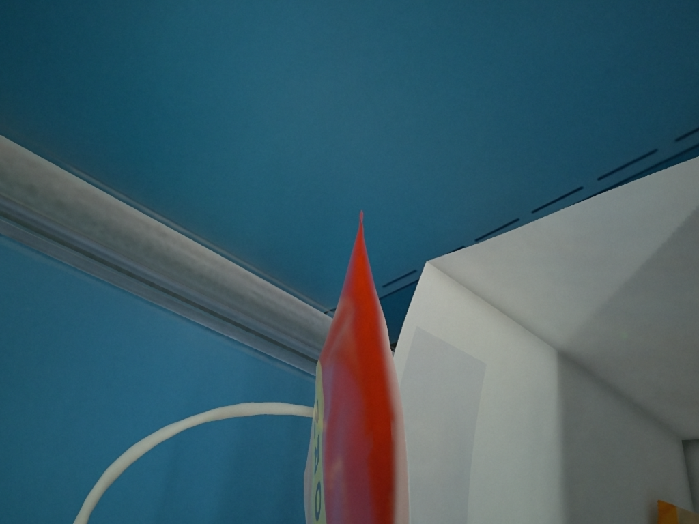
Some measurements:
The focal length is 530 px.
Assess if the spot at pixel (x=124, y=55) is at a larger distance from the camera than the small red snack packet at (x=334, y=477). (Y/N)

Y.

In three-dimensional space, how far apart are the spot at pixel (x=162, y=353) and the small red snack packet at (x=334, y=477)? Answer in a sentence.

The Euclidean distance from the spot at pixel (x=162, y=353) to the small red snack packet at (x=334, y=477) measures 35.0 centimetres.

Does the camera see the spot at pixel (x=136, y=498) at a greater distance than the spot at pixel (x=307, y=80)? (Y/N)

Y.

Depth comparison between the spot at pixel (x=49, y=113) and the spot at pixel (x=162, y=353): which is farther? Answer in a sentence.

Between the spot at pixel (x=49, y=113) and the spot at pixel (x=162, y=353), the greater distance from the camera belongs to the spot at pixel (x=162, y=353).

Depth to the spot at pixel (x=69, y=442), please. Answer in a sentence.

The spot at pixel (x=69, y=442) appears at a camera distance of 32.8 centimetres.

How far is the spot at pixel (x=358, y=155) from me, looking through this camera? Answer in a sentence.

The range from the camera to the spot at pixel (x=358, y=155) is 32.2 centimetres.

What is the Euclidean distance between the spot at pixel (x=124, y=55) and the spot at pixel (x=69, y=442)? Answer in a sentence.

Going straight from the spot at pixel (x=124, y=55) to the spot at pixel (x=69, y=442) covers 23.0 centimetres.

